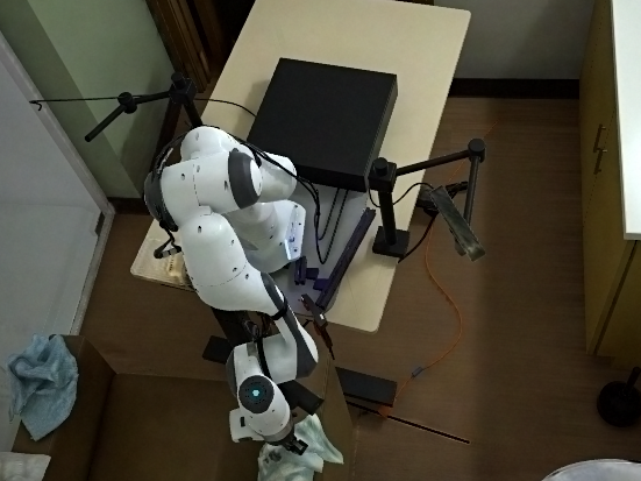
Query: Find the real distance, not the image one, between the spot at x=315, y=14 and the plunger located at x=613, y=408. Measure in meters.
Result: Around 1.51 m, point to point.
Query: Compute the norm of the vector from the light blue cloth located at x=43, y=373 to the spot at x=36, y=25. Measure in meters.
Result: About 1.00 m apart.
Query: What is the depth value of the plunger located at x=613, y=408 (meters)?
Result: Around 2.55 m.
